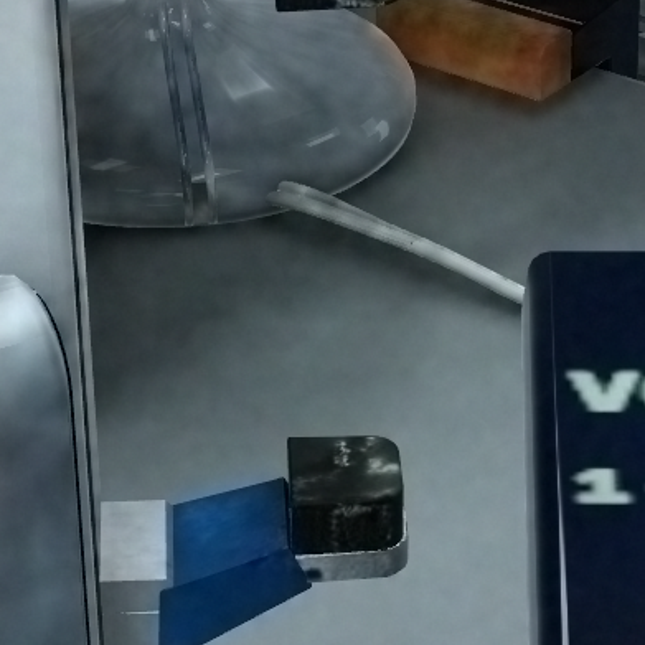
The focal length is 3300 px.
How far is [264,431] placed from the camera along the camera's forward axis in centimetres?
76.0

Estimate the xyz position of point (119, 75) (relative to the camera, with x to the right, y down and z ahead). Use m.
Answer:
(-0.053, -0.065, 0.867)

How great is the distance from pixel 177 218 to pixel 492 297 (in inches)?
3.46

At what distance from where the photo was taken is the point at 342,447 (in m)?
0.493

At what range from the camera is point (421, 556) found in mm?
714

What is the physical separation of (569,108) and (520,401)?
0.508ft

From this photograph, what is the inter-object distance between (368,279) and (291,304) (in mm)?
22

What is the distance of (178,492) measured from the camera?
2.423 feet

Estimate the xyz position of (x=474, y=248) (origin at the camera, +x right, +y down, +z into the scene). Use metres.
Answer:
(0.038, -0.019, 0.834)

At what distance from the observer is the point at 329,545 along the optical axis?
485 mm

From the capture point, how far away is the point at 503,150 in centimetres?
88.0

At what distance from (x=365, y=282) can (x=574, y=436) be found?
336mm

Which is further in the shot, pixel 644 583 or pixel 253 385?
pixel 253 385

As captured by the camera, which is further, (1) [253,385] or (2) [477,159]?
(2) [477,159]

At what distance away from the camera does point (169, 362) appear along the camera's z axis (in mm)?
788

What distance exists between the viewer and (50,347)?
42.2 centimetres

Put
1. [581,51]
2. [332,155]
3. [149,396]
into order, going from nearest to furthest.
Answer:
[149,396]
[332,155]
[581,51]
